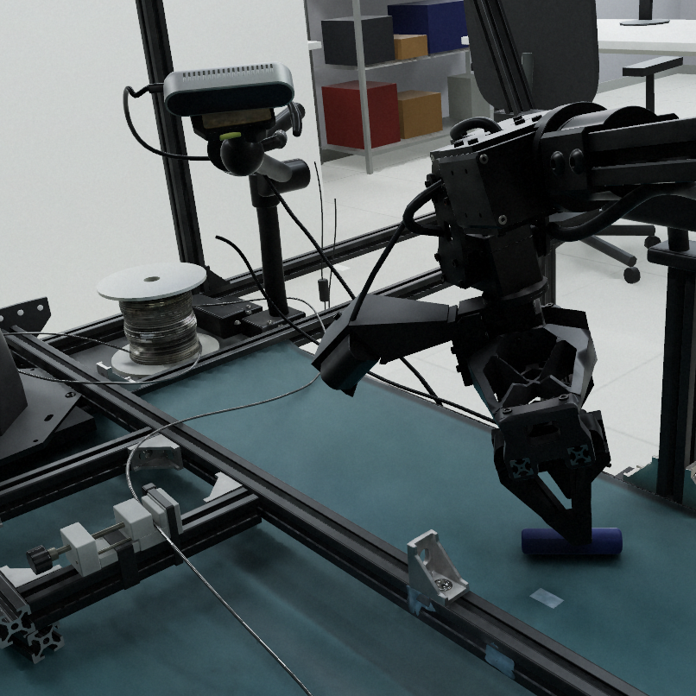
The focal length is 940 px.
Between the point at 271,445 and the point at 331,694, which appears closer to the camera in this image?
the point at 331,694

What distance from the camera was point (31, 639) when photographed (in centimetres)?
53.3

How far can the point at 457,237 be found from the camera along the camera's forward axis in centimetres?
49.5

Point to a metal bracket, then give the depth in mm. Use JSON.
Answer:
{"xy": [443, 587], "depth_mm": 496}

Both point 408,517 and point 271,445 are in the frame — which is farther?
point 271,445

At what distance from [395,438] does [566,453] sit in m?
0.283

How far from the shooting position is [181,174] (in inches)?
39.92

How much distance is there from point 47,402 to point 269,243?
0.272 meters

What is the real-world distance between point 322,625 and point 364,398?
29.6cm

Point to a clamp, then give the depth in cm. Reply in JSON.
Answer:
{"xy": [127, 541], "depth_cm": 55.8}

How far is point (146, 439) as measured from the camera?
67.0 centimetres

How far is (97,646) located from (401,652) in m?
0.177

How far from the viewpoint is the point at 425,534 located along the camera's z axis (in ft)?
1.654

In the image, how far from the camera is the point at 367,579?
540 millimetres

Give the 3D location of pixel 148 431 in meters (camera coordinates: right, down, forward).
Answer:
(-0.148, 0.063, 0.715)

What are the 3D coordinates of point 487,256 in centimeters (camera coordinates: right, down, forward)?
(7.4, -4.9, 50.0)

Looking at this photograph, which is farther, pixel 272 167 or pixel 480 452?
pixel 272 167

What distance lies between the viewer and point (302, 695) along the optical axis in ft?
1.618

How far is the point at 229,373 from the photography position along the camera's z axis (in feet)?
2.895
